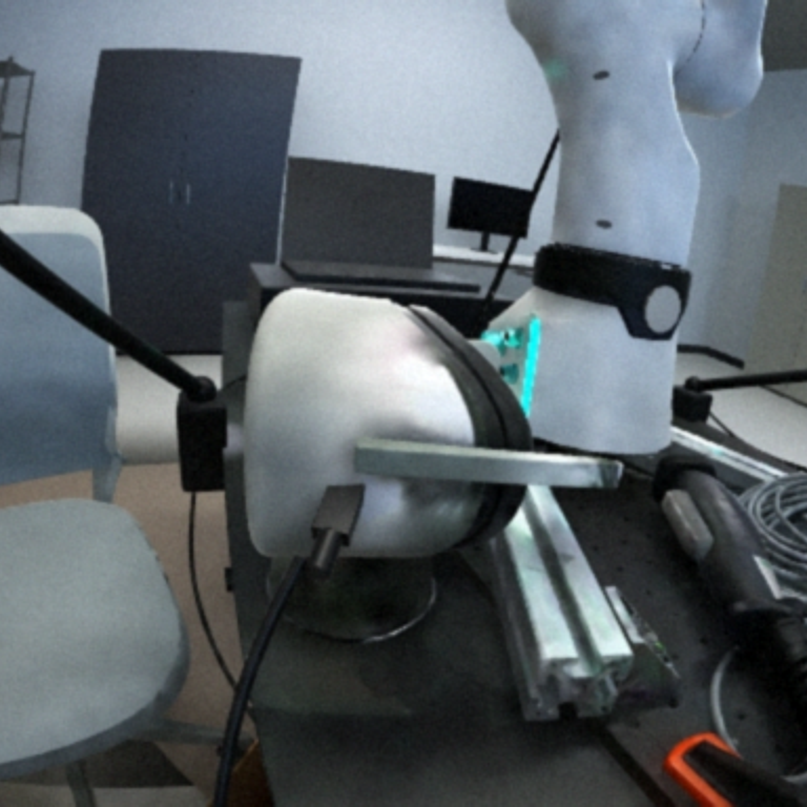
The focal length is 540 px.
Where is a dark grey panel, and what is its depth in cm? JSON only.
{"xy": [387, 230], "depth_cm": 109.1}
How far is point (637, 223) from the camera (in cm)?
34.8
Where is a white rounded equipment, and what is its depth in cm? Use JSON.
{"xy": [341, 429], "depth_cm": 15.9}
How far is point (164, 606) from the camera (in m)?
0.527
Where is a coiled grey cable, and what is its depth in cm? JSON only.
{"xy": [766, 505], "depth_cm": 36.2}
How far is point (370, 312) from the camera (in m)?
0.196
